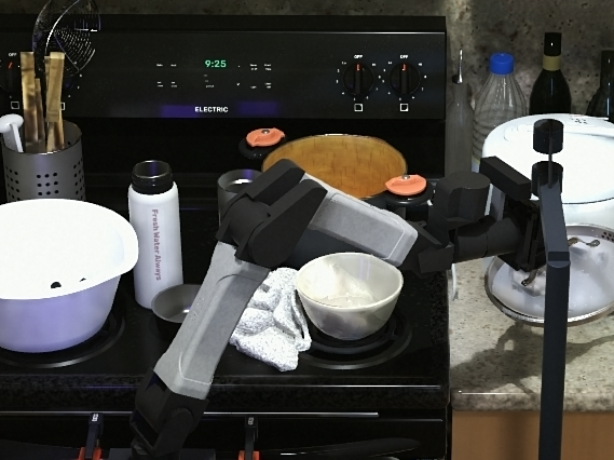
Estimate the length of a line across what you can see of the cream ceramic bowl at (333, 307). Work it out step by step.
True size ~ 15.3 cm
Edge pixels: (300, 269), (390, 314)
Apparent size = sqrt((390 - 300)**2 + (314 - 269)**2) = 101 px
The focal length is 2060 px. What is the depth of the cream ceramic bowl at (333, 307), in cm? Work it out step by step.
Distance = focal length * true size / apparent size = 2060 * 15.3 / 101 = 312.1 cm
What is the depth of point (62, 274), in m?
3.094
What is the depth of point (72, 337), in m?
2.935
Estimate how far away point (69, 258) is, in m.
3.087
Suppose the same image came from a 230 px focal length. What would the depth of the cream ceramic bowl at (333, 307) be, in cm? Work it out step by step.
Distance = focal length * true size / apparent size = 230 * 15.3 / 101 = 34.8 cm
